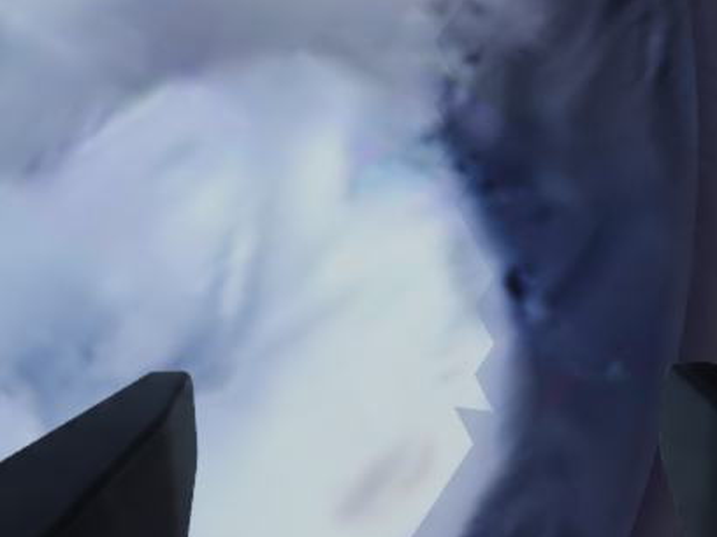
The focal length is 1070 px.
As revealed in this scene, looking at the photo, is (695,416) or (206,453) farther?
(206,453)

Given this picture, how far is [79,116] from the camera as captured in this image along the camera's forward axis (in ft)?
0.740

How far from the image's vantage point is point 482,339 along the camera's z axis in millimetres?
230

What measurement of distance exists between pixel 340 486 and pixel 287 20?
99 millimetres

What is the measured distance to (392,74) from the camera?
0.230 m

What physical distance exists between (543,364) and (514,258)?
24mm

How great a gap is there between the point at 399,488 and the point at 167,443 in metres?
0.134

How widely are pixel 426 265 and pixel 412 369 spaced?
0.86 inches

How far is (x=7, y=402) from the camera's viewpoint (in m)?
0.219

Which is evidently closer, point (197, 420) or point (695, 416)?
point (695, 416)

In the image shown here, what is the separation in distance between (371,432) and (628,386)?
2.11 inches

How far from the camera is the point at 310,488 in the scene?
21.6 centimetres

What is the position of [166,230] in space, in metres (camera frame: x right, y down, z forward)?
(-0.040, -0.008, 0.219)

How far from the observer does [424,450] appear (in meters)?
0.224

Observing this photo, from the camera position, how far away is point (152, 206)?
0.721 feet

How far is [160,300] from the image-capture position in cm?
21.8

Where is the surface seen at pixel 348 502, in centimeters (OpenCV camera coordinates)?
(-0.2, 4.8, 21.9)

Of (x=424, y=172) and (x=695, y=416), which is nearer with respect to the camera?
(x=695, y=416)

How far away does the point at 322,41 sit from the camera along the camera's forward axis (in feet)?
0.749

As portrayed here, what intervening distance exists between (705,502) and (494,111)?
0.152 m

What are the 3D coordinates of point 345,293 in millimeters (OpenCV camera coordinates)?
(-3, 5, 218)
